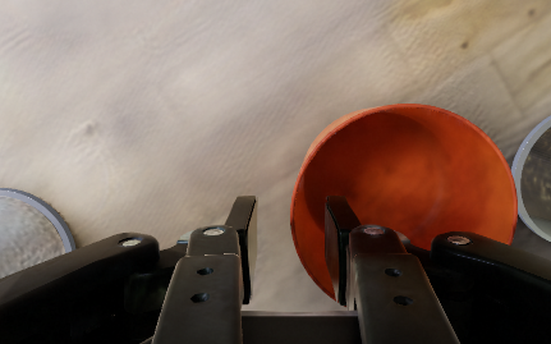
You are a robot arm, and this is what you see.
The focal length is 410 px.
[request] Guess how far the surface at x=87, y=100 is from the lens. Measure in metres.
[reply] 0.179 metres
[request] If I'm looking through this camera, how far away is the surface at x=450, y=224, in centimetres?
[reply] 16.5 centimetres
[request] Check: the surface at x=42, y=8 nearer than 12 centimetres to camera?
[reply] no
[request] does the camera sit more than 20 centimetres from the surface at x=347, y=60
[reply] no
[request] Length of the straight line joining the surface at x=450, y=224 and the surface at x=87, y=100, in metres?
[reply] 0.164 metres
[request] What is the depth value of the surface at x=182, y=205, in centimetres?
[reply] 18.6 centimetres
